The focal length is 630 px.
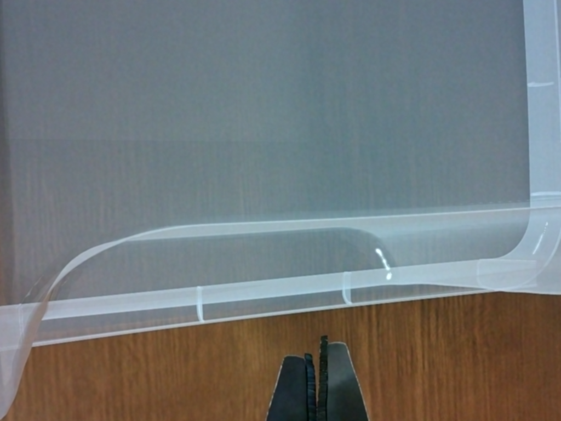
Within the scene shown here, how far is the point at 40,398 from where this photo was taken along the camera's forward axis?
17.3cm

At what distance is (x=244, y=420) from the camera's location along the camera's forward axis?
19.6 cm

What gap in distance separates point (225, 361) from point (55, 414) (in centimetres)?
5.1

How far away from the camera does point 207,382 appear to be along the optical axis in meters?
0.191

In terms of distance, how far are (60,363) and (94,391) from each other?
1.3 cm

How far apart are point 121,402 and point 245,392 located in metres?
0.038

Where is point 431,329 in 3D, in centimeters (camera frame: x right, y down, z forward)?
(5.3, 4.2, 22.2)

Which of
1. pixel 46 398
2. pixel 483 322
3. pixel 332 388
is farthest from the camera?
pixel 483 322

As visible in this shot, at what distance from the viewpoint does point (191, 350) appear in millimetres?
189

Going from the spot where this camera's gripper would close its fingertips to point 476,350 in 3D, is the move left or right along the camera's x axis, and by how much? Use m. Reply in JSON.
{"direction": "right", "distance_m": 0.067}

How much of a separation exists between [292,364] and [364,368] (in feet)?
0.402

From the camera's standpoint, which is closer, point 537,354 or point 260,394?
point 260,394

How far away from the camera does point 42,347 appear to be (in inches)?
6.83

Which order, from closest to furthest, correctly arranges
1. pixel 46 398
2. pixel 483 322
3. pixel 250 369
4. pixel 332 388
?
pixel 332 388 < pixel 46 398 < pixel 250 369 < pixel 483 322

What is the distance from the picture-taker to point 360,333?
211 millimetres

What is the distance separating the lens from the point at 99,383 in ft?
0.588

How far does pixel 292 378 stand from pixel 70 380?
0.106 metres

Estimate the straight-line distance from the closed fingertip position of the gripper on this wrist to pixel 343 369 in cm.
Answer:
1.2

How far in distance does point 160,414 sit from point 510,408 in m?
0.133

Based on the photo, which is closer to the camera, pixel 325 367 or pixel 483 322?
pixel 325 367

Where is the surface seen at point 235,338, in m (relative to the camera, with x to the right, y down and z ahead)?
(-0.014, 0.040, 0.195)

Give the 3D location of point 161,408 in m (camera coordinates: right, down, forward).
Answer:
(-0.035, 0.059, 0.186)

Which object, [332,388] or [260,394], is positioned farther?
[260,394]

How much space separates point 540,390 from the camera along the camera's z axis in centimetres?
24.1

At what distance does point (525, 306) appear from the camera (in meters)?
0.238

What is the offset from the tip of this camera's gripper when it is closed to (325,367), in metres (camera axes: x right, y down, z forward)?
(0.002, -0.004, -0.011)

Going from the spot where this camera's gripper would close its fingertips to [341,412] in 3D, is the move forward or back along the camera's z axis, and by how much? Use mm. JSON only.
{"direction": "back", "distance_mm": 20}
